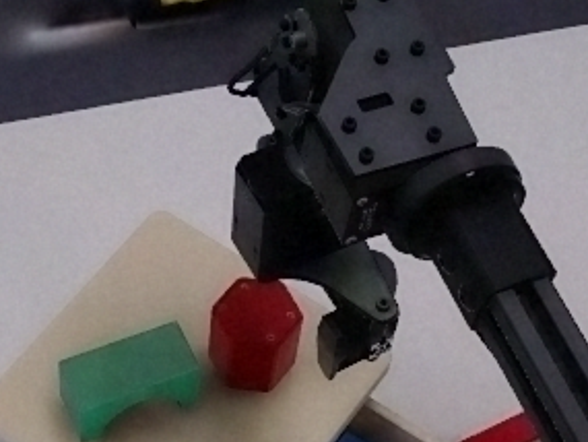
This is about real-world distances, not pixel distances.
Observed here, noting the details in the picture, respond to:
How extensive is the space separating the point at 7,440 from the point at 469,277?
29.9 centimetres

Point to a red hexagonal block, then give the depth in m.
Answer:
(254,337), 0.632 m

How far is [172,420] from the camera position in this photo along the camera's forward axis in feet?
2.136

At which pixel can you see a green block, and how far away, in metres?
(98,379), 0.626 metres

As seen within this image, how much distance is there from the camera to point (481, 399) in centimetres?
79.6

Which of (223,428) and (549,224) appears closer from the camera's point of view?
(223,428)

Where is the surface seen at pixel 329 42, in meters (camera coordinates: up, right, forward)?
(0.058, 0.011, 0.453)

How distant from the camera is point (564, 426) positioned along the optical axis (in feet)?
1.290

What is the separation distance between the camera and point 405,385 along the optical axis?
0.797 m

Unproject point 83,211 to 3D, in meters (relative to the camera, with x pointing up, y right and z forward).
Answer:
(0.005, -0.129, 0.851)

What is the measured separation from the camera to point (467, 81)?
3.115ft

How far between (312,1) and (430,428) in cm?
38.1

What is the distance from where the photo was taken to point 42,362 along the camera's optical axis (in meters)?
0.664

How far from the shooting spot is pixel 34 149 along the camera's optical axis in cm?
87.7

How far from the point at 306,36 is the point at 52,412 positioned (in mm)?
264

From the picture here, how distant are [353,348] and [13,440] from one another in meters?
0.181

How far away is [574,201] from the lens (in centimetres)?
89.4

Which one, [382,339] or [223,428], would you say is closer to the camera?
[382,339]
